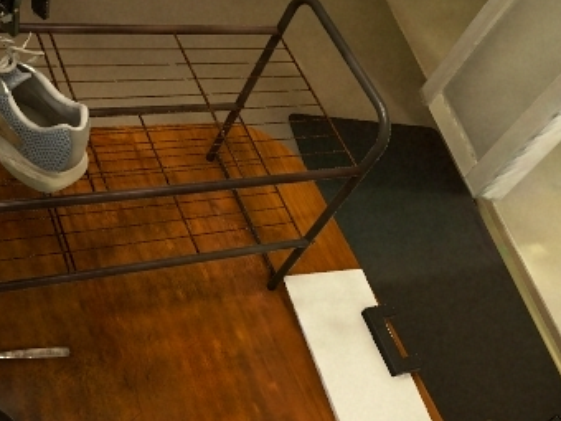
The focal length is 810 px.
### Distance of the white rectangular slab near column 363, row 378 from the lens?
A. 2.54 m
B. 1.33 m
B

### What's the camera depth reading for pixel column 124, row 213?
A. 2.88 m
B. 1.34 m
B

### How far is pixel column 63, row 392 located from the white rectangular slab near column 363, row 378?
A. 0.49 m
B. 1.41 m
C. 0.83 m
A

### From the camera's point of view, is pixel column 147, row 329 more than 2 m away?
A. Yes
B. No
B

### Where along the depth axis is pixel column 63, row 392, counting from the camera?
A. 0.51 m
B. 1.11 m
B

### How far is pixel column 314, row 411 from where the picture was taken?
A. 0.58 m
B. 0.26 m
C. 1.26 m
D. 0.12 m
C

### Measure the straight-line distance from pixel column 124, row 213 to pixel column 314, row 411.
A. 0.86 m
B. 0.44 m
B

